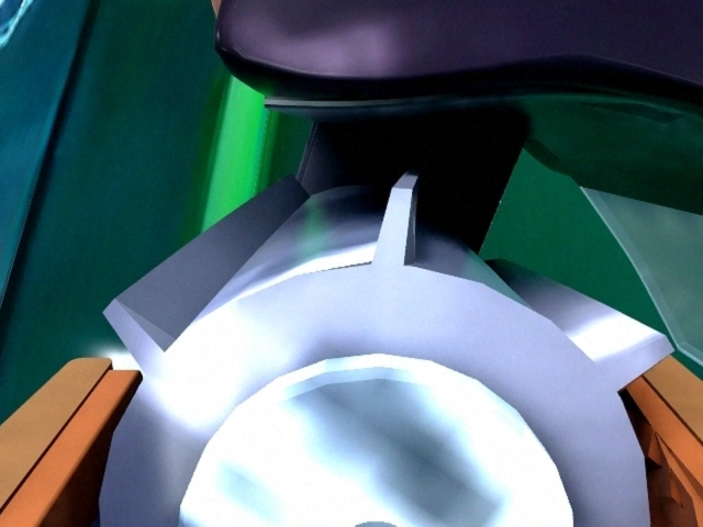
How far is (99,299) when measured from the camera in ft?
2.041

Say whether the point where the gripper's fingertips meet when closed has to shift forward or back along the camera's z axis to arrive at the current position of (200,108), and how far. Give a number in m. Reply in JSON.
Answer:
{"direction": "forward", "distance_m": 0.551}

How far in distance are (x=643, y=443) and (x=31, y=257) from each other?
0.802m

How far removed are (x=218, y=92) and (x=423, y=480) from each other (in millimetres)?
605

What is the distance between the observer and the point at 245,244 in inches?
2.67

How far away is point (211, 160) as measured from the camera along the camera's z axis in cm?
57.6

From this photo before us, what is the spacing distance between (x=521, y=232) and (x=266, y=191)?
277 millimetres

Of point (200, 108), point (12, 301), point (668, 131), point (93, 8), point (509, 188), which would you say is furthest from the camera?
point (93, 8)

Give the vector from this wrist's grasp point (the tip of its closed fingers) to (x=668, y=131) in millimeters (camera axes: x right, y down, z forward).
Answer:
(31, -29, 0)

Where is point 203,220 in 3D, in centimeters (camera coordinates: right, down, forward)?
(-12.1, -3.5, 52.4)

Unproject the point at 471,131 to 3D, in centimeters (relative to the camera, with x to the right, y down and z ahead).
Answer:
(2.4, -2.6, 12.7)

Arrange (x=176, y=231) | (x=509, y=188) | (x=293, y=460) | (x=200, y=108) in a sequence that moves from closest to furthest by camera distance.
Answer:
(x=293, y=460) < (x=509, y=188) < (x=176, y=231) < (x=200, y=108)

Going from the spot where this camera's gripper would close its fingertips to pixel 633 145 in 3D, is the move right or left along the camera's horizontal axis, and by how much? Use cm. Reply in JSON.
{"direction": "right", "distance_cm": 3.4}

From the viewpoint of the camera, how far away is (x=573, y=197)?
1.087 ft

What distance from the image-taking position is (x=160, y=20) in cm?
73.4

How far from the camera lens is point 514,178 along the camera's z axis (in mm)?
357

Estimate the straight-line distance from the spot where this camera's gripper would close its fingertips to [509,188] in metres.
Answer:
0.310

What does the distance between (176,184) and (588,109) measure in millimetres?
567

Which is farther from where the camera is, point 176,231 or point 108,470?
point 176,231

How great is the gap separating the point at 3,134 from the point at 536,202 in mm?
817

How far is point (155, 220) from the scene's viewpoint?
60.4 centimetres

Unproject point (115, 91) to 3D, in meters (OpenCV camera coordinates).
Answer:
(-0.275, -0.201, 0.749)

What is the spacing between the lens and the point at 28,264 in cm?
75.0

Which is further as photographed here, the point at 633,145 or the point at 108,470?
the point at 633,145

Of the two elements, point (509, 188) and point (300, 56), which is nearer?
point (300, 56)

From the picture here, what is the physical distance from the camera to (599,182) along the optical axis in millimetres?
113

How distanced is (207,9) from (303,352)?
702 mm
